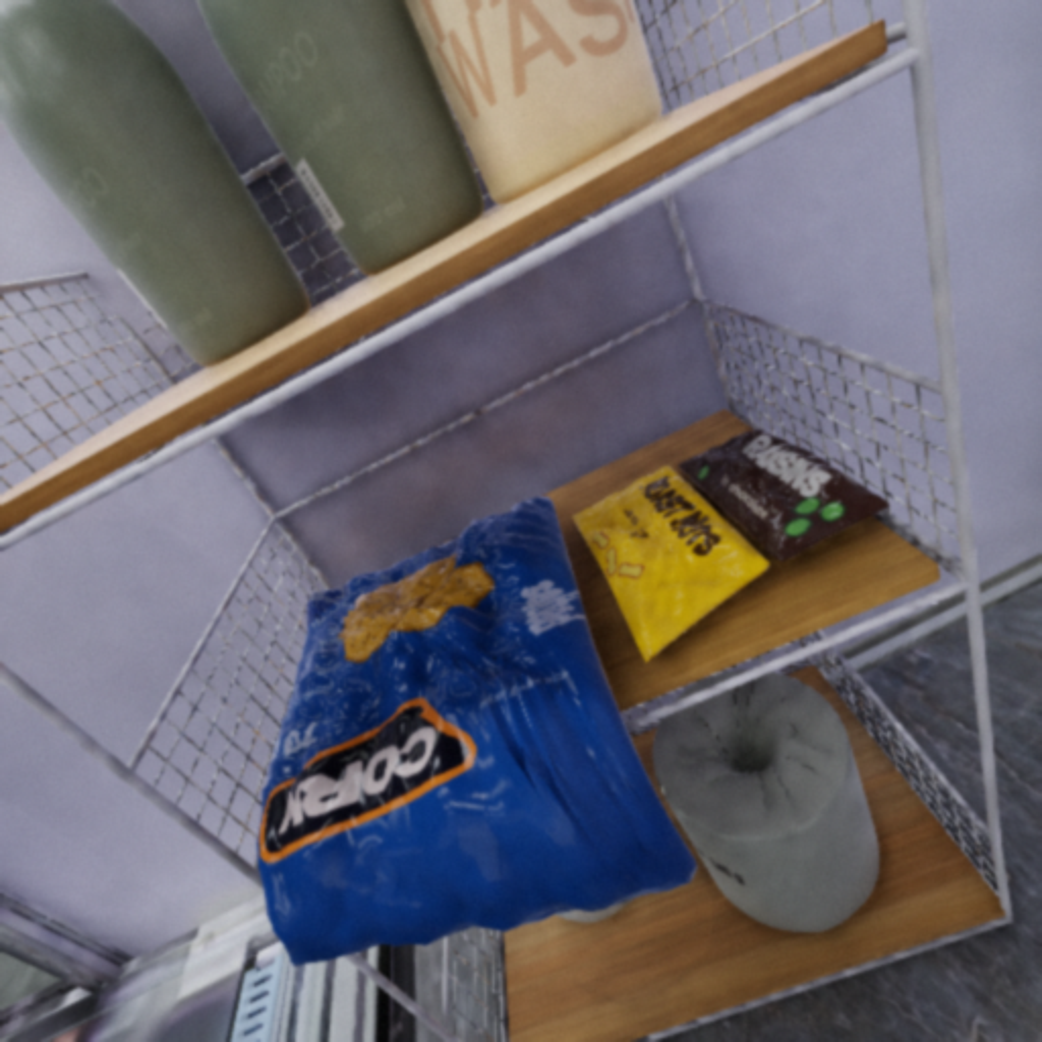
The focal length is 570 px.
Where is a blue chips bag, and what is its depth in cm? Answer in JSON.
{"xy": [497, 776], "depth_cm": 18.2}
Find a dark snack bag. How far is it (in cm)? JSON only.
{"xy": [784, 489], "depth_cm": 24.7}
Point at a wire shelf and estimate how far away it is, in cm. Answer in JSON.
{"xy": [548, 996], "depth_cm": 35.9}
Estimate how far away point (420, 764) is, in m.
0.196
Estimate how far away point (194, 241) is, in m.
0.228
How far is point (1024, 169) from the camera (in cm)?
36.2
